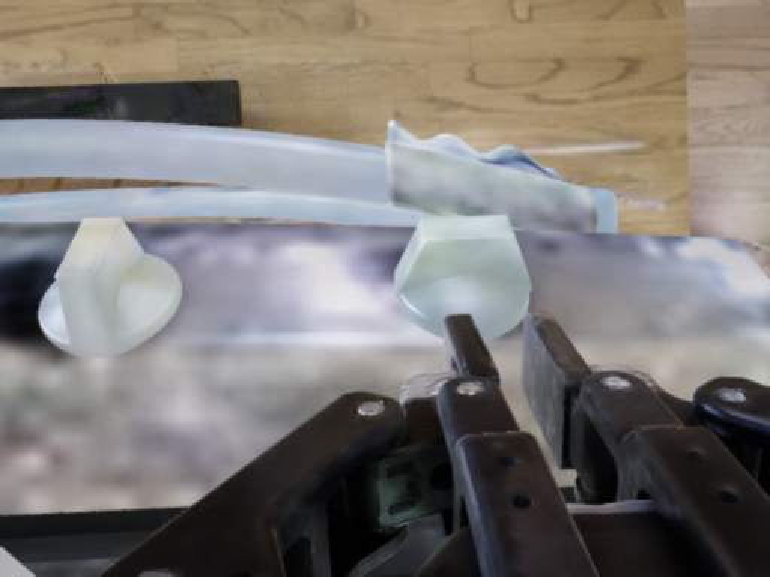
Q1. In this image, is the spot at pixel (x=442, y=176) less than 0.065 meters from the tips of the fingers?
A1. Nope.

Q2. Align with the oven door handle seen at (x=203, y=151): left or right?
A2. Left.

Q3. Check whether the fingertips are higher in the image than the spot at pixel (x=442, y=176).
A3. Nope.

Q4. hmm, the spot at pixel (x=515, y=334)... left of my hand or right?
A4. Right.

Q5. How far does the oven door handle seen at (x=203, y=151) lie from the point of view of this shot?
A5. 0.298 meters.

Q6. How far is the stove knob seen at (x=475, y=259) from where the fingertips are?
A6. 0.064 meters.

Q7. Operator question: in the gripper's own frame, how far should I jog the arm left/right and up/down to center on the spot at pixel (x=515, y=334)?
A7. 0.018 meters to the right / 0.022 meters down.

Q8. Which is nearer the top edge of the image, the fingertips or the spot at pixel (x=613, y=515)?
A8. The fingertips.

